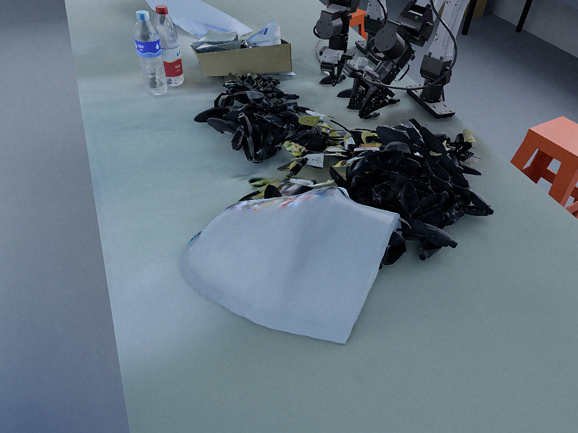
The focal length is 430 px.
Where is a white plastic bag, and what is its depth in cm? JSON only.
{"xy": [248, 250], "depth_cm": 74.9}
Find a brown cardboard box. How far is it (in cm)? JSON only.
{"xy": [226, 66], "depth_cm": 131.3}
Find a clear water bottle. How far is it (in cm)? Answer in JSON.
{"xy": [153, 66], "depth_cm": 119.2}
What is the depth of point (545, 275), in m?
0.869
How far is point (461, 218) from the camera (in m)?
0.977
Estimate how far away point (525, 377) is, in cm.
69.3
